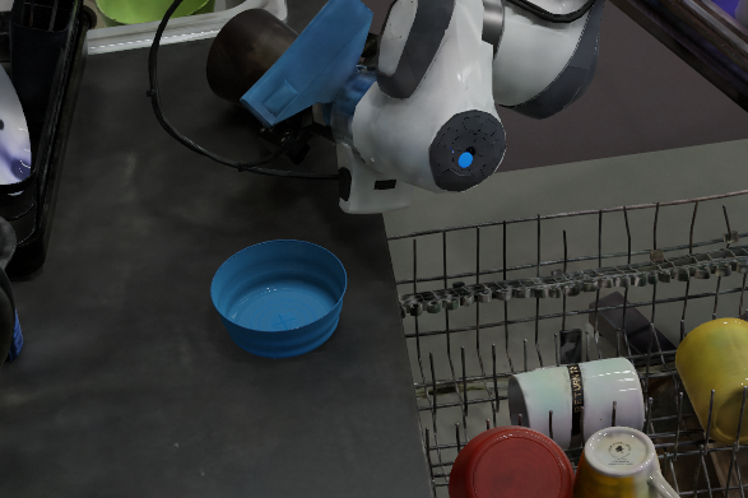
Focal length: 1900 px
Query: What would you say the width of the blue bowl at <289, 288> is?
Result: 0.12 m wide.
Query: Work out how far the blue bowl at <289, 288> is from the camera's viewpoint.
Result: It's about 1.73 m away.
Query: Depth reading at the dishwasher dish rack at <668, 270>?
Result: It's 1.89 m away.
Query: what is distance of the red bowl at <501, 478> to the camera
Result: Its depth is about 1.76 m.
